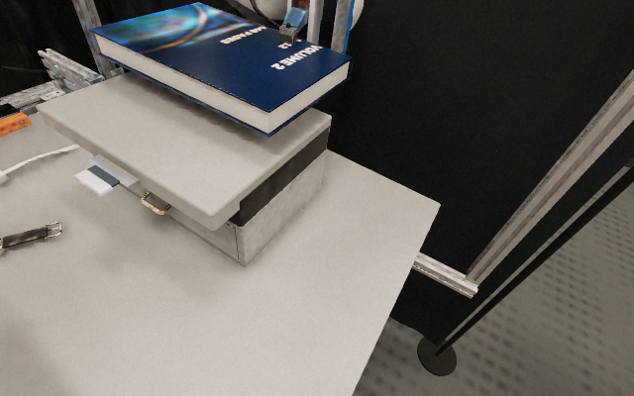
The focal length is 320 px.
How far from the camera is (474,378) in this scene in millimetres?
1122

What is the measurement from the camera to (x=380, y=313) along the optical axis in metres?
0.339

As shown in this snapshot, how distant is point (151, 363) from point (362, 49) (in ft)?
2.088

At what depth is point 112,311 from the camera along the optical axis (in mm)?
311

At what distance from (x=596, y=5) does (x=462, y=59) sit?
0.181 metres

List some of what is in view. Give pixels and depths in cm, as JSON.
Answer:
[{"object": "blue book", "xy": [249, 89], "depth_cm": 28.4}, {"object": "small orange block", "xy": [14, 120], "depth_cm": 47.0}, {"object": "wristwatch", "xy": [25, 238], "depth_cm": 34.6}]

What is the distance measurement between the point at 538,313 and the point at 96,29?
1.648 metres

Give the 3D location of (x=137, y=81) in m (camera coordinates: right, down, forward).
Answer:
(-0.212, -0.137, 0.380)

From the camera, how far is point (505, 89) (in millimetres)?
560

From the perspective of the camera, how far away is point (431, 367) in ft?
3.676

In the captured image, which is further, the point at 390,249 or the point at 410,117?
the point at 410,117

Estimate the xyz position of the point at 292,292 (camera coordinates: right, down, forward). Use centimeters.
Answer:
(-2.6, 10.1, 34.5)

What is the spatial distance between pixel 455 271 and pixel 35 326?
1.965 ft

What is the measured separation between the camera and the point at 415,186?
77.3 centimetres

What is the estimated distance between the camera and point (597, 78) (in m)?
0.496

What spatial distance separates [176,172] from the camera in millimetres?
281

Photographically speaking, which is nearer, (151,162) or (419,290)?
(151,162)

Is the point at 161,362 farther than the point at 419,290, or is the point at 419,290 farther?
the point at 419,290
